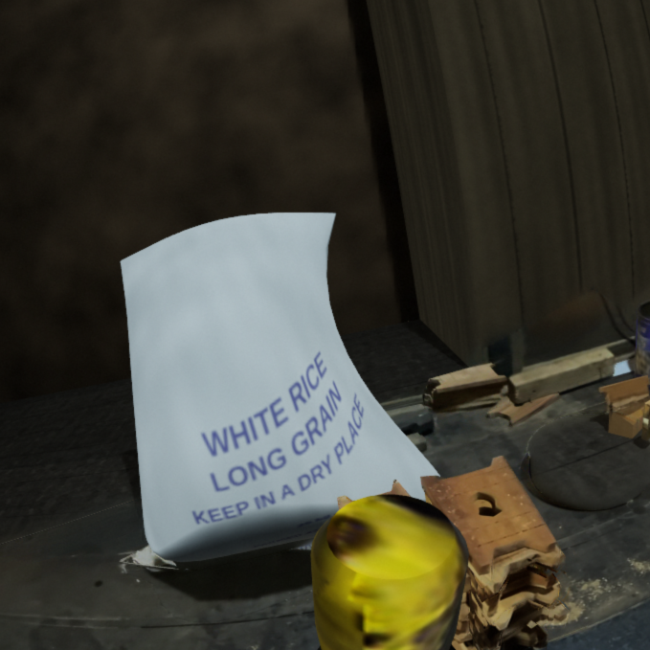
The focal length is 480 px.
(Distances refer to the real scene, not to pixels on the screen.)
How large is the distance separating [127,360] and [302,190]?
0.99 meters

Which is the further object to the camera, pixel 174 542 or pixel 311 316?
pixel 311 316

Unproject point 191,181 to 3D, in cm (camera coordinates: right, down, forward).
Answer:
(-51.3, -53.8, 171.4)

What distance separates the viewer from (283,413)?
1.831 ft

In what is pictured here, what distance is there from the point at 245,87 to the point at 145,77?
15.94 inches

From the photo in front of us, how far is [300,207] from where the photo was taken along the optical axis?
1765 millimetres

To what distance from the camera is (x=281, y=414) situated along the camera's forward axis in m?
0.56

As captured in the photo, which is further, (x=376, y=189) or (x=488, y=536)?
(x=376, y=189)

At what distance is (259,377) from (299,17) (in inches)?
62.70

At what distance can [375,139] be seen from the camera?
1713 mm

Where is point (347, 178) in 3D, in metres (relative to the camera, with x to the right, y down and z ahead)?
(0.081, -0.553, 1.747)

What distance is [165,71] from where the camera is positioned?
159.5cm

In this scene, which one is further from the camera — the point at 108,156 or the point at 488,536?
the point at 108,156

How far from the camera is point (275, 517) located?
1.736 ft

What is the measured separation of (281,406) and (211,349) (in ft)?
0.36

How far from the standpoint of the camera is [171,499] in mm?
509

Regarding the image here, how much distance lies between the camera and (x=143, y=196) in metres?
1.72
